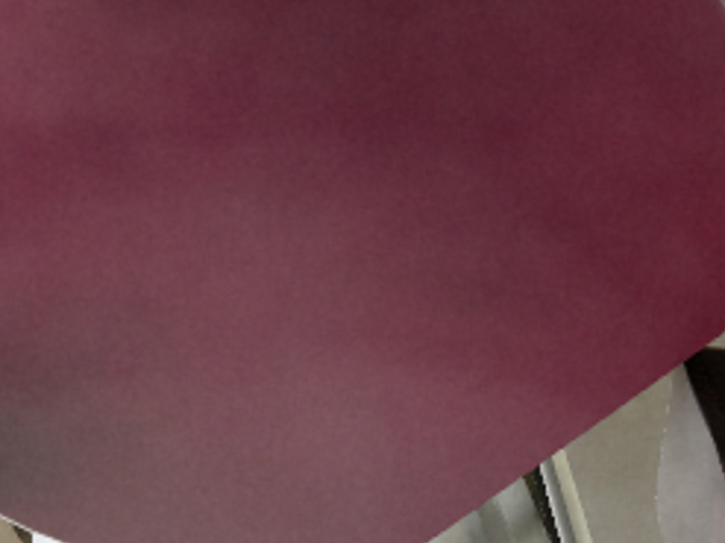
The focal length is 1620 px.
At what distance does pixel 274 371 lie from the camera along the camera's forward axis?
15.8 centimetres

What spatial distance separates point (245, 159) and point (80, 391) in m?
0.030

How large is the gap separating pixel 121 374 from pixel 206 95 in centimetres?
3.1

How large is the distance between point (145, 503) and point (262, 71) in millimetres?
49

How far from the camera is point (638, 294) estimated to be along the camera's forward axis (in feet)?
0.506

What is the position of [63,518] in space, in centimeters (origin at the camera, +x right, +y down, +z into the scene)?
(-3.1, 2.5, 16.6)

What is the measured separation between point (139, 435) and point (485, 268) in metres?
0.039

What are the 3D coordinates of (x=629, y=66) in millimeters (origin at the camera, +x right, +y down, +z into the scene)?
(23, -18, 142)

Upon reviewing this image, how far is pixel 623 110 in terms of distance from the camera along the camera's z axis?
5.68 inches

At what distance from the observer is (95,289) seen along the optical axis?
15.3 centimetres

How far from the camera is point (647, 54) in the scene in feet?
0.465

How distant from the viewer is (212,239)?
150 millimetres

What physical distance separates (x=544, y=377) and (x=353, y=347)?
19 millimetres

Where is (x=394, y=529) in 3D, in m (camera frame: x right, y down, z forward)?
(0.003, 0.027, 0.168)

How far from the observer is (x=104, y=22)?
139mm

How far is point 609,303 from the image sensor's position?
0.507ft

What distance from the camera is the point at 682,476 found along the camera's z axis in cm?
16.3
